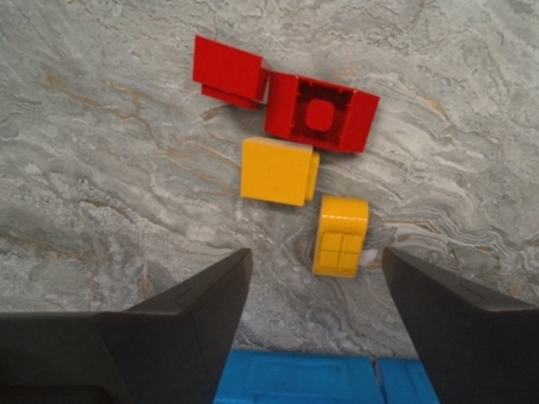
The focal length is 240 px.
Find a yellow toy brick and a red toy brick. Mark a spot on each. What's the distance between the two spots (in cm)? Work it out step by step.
Yellow toy brick: at (267, 167), depth: about 13.4 cm
Red toy brick: at (305, 101), depth: about 14.1 cm
Gap across the image: about 4.7 cm
Depth gap = 14.1 - 13.4 = 0.7 cm
Distance = sqrt(gap across the image^2 + depth gap^2) = sqrt(4.7^2 + 0.7^2) = 4.8 cm
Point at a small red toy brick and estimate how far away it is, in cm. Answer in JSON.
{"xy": [224, 69], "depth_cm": 11.4}
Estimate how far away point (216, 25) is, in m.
0.133
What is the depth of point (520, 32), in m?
0.129
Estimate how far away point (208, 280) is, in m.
0.073
